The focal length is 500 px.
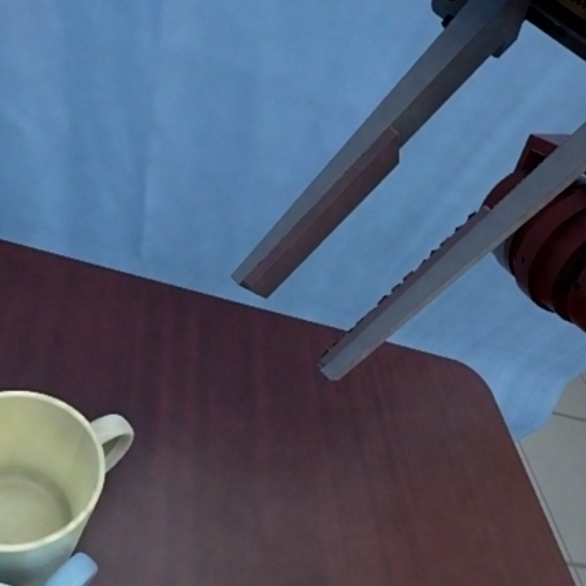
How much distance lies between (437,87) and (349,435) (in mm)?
364

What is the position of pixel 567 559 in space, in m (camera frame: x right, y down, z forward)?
(0.823, 0.822, 1.549)

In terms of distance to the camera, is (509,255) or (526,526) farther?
(526,526)

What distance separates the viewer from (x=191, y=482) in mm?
346

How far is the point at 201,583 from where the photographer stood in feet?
0.98

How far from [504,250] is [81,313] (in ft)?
1.04

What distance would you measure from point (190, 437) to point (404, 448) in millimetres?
217

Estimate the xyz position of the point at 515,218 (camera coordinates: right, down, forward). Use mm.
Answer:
(49, -15, 128)

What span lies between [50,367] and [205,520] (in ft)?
0.54

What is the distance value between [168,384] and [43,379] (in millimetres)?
98

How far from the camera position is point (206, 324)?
468 mm

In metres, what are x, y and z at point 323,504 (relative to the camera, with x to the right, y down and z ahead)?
(0.023, 0.172, 0.390)

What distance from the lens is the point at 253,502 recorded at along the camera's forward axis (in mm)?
360

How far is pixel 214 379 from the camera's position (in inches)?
16.78

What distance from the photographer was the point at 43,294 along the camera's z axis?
40.1 centimetres

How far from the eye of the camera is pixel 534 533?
19.06 inches

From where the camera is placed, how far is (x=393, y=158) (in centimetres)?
14.8

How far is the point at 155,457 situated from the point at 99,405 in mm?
59

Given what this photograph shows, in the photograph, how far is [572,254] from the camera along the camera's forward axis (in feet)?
0.95

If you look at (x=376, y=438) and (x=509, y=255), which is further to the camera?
(x=376, y=438)
